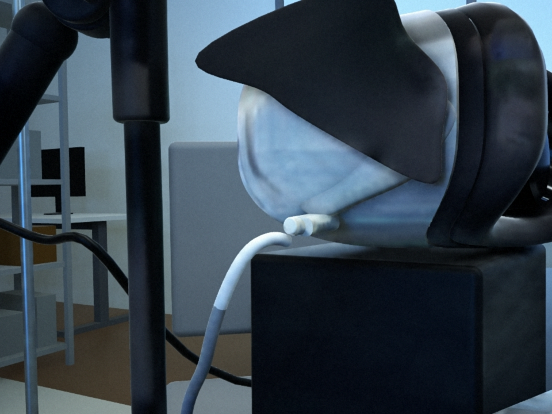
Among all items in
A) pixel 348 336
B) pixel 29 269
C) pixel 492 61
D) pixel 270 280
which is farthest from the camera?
pixel 29 269

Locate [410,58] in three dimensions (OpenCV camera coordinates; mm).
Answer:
(42, -46, 184)

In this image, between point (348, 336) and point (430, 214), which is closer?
point (430, 214)

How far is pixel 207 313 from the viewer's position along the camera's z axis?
129.4 centimetres

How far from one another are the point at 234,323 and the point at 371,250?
1.055 meters

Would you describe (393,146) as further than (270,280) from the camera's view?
No

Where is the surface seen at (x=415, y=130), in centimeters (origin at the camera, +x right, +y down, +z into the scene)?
(4.3, -2.4, 18.4)

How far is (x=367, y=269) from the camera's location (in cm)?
23.8

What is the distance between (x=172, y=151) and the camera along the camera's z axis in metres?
1.279

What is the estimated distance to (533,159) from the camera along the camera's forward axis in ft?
0.567

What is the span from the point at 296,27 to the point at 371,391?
5.60 inches

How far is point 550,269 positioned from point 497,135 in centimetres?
89.1

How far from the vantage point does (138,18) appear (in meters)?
0.243

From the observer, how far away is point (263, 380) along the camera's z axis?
26.9cm

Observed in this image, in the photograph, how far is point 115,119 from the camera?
9.88 inches

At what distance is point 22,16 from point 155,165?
0.084 metres

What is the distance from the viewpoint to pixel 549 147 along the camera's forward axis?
0.968ft
